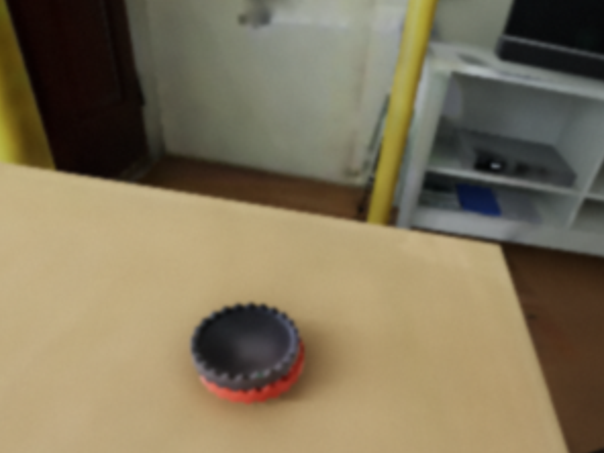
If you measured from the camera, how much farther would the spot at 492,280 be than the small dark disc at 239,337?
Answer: 1.9 in
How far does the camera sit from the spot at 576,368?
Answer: 41.8 in
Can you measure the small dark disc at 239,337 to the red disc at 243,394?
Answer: 0.7 in
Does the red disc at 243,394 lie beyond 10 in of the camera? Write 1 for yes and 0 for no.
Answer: 0
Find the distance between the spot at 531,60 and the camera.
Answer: 47.5 in
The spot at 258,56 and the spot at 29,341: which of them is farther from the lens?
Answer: the spot at 258,56
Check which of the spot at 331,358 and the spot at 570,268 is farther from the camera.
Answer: the spot at 570,268
